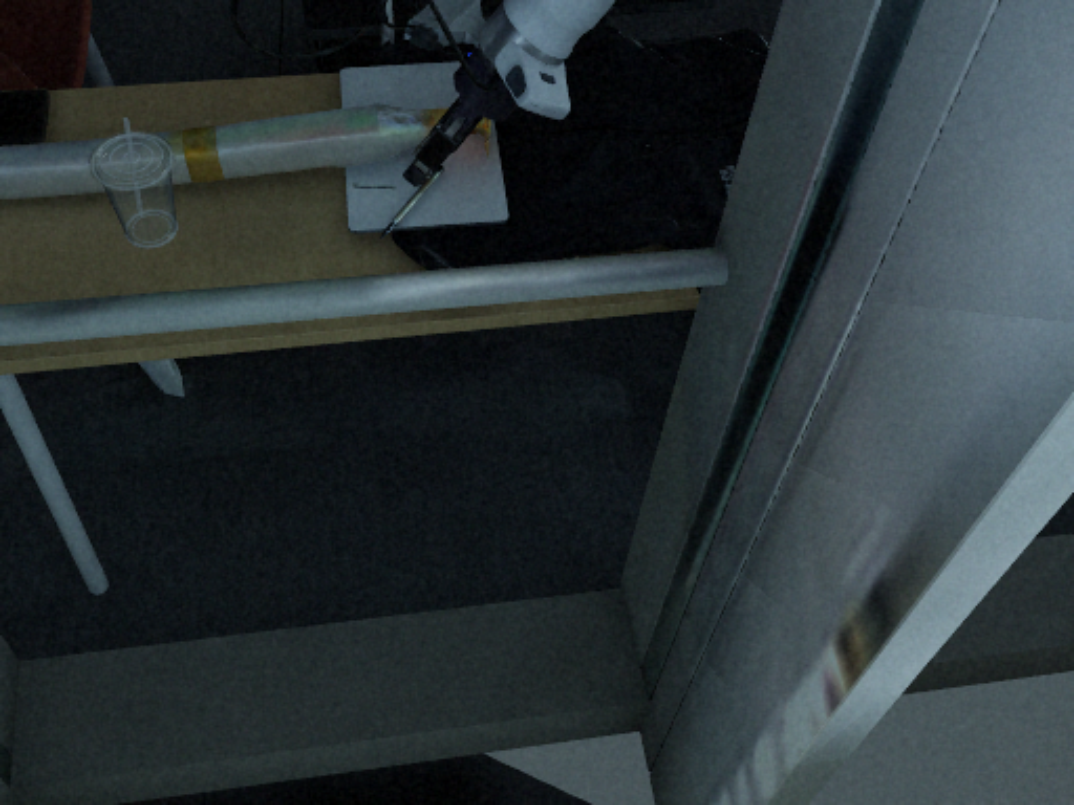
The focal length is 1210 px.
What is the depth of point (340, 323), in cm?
144.5
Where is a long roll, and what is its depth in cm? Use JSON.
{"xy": [334, 143], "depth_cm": 151.2}
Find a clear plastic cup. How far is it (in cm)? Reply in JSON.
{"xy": [158, 219], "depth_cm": 145.2}
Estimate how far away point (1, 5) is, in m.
2.227
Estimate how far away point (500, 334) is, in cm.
233.4
